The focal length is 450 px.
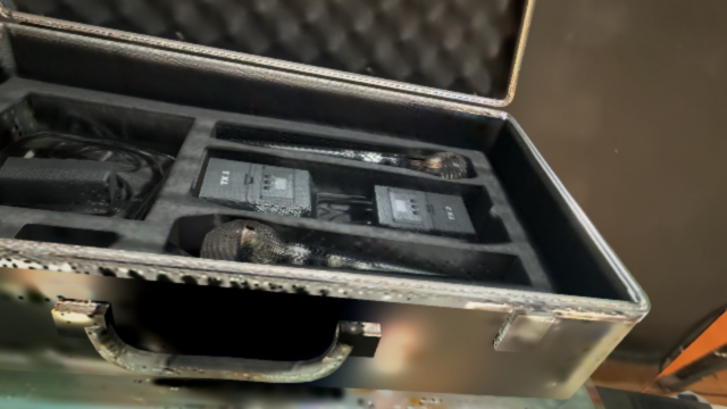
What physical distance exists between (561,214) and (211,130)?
0.320 m

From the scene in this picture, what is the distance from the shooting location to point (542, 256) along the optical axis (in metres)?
0.372

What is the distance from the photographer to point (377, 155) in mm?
455

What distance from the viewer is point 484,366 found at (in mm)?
292

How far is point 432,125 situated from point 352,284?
29.0 centimetres

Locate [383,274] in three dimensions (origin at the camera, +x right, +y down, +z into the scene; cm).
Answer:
(1.4, 4.9, 31.5)

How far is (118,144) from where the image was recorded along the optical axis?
0.431 meters

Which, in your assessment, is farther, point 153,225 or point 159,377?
point 153,225

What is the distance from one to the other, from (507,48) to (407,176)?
18.8 centimetres

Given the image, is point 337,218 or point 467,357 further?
point 337,218

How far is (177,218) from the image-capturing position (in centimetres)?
31.6

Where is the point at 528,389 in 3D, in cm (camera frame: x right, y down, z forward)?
(11.6, 12.9, 31.3)

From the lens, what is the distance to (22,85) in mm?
412

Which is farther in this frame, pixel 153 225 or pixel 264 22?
pixel 264 22

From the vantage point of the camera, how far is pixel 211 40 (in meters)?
0.436

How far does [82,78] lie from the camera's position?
427 millimetres

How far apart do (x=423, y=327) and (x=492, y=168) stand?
0.868 feet
